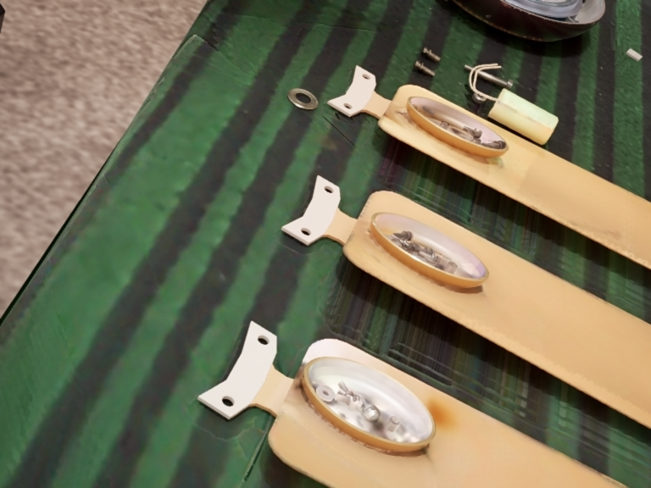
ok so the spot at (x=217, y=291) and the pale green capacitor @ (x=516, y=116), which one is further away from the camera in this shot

pale green capacitor @ (x=516, y=116)

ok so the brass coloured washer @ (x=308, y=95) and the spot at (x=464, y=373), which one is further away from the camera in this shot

brass coloured washer @ (x=308, y=95)

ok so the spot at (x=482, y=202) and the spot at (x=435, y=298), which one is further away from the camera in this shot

spot at (x=482, y=202)

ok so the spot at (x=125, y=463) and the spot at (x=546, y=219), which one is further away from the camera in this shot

spot at (x=546, y=219)

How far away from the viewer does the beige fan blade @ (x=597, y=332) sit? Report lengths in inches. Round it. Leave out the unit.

30

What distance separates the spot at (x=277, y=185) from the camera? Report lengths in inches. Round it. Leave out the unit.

30

